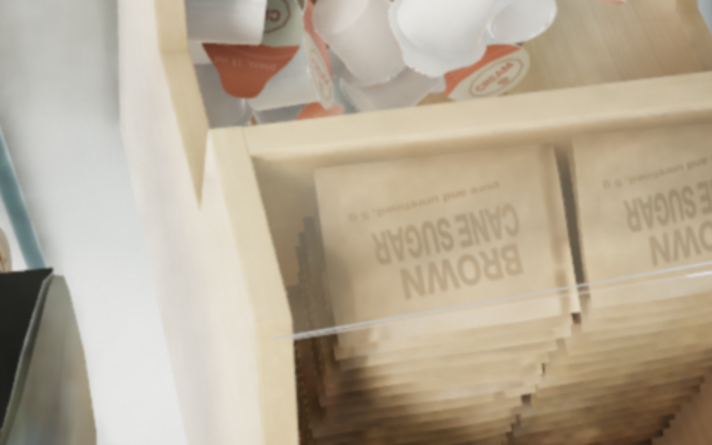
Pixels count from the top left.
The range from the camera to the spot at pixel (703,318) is 37.2 cm.
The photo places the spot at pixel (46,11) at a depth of 46.2 cm.
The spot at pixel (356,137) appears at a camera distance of 32.2 cm.
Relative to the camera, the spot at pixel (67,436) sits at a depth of 9.4 cm.
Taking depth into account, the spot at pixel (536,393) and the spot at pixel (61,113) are 22.3 cm apart.
